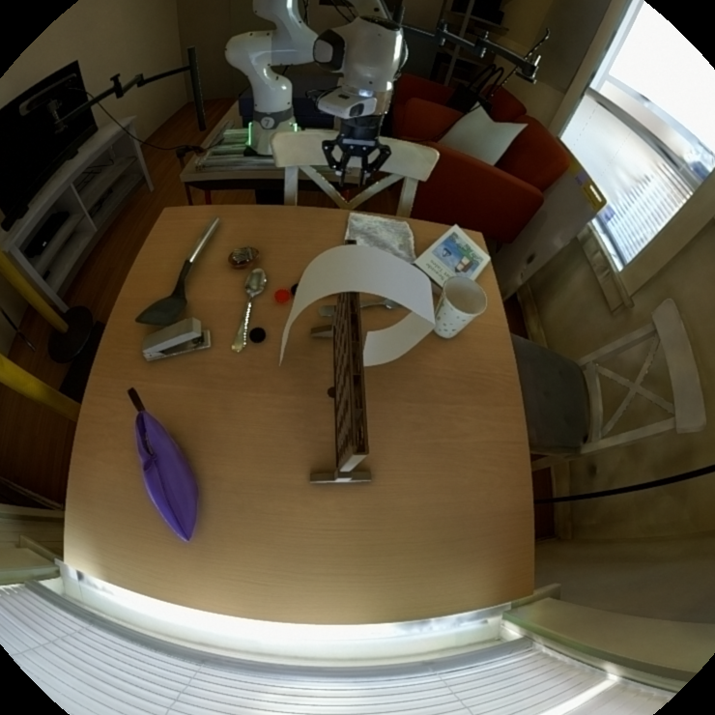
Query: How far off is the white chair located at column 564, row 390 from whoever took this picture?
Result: Approx. 908 mm.
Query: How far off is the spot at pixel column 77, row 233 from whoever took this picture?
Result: Approx. 1345 mm.
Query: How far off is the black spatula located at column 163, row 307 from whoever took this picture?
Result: Approx. 543 mm.
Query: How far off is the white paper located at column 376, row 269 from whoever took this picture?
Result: Approx. 361 mm.
